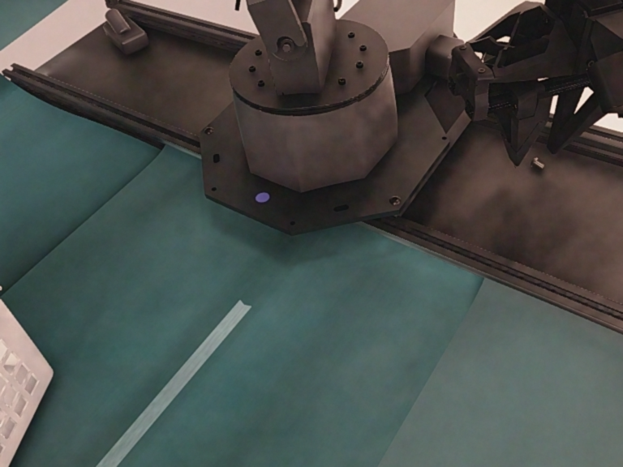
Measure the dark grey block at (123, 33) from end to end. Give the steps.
Real size ≈ 6.2 cm
Edges: (104, 15), (141, 49)
Size in the image = √((141 - 104)² + (49 - 15)²) = 50 px
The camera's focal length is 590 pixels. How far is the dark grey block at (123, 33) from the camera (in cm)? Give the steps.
Depth = focal length · real size / size in the image = 590 · 6.2 / 50 = 73.2 cm
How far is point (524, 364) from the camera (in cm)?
38.6
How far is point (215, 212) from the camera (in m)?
0.518
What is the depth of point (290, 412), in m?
0.387
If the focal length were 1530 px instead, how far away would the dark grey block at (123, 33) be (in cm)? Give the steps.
Depth = focal length · real size / size in the image = 1530 · 6.2 / 50 = 189.7 cm
